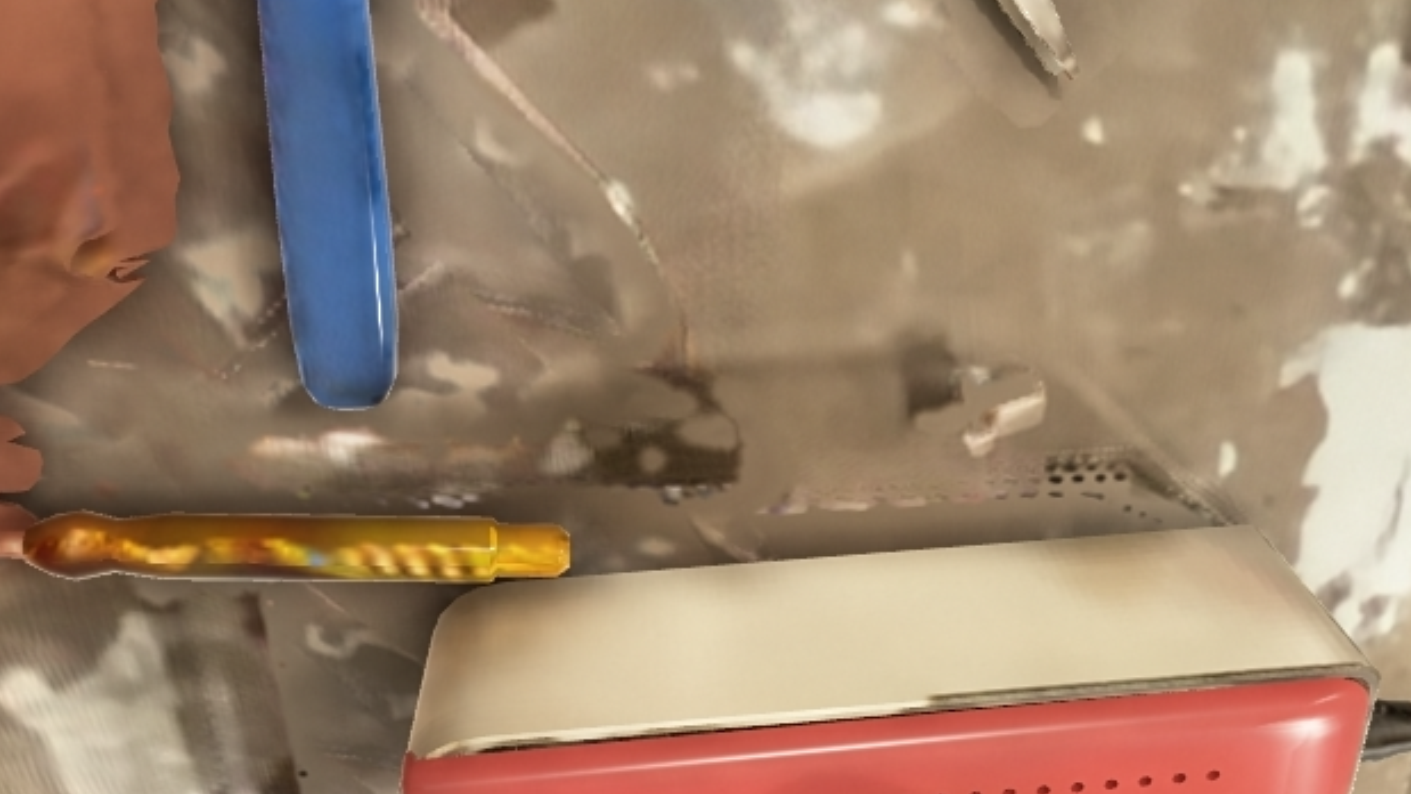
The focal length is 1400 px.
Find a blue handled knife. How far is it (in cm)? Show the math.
Pixel: (317, 62)
Edge pixels: (262, 57), (373, 43)
Size in pixels = √((373 − 262)² + (57 − 43)²) = 112 px
Real size ≈ 1.5 cm
Depth = focal length × real size / size in pixels = 1400 × 1.5 / 112 = 18.8 cm
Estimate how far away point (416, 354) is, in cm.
22.1
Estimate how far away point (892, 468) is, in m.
0.238
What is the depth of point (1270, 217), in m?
0.219
